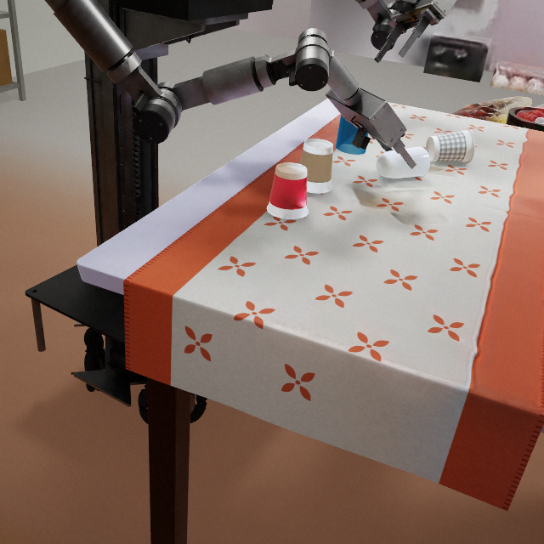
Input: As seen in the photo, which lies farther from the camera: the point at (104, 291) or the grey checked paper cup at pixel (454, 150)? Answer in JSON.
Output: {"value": "point at (104, 291)"}
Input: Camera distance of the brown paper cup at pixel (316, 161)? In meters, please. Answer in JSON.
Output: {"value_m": 1.13}
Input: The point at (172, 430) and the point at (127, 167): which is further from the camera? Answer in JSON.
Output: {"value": "point at (127, 167)"}
